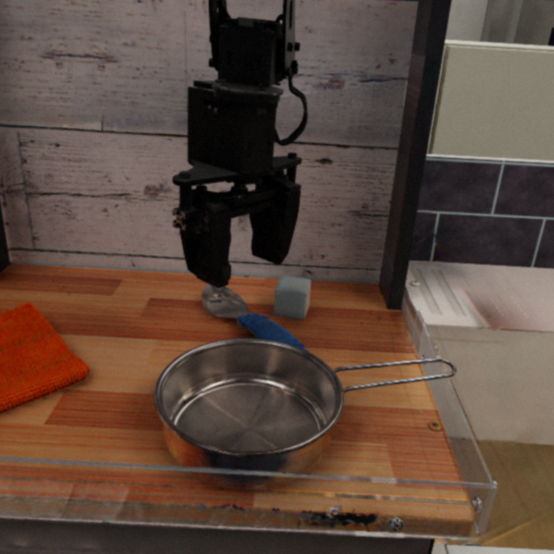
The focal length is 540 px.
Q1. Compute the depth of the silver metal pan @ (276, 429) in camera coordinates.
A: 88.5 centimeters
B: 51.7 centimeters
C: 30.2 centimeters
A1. C

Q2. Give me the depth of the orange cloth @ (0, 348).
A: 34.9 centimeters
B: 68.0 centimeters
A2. A

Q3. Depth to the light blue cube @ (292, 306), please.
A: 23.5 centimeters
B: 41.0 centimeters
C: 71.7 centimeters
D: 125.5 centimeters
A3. B

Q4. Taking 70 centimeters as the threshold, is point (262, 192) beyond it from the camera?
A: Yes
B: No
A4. B

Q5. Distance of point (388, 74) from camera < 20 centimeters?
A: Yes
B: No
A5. B

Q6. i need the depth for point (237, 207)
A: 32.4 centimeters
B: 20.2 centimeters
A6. A

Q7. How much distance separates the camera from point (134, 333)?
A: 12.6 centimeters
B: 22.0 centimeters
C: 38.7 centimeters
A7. C

